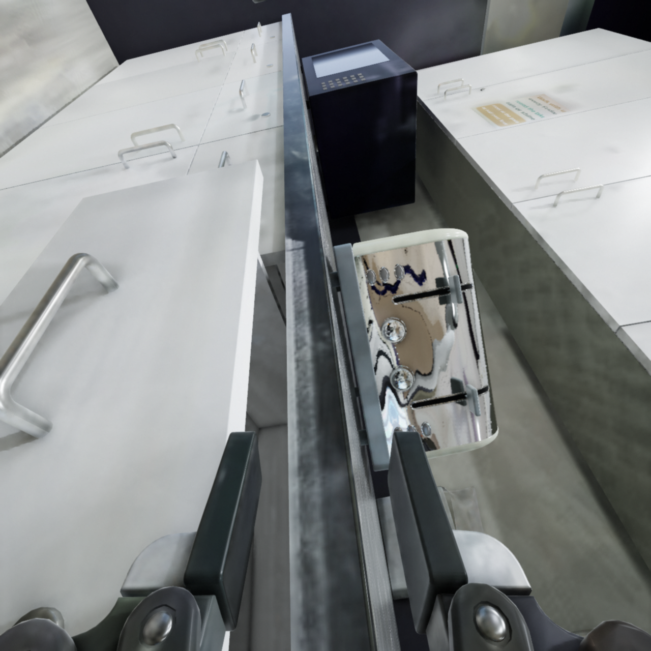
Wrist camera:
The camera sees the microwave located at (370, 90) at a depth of 1.03m.
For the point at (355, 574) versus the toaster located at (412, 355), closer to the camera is the point at (355, 574).
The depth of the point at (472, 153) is 1.02m.
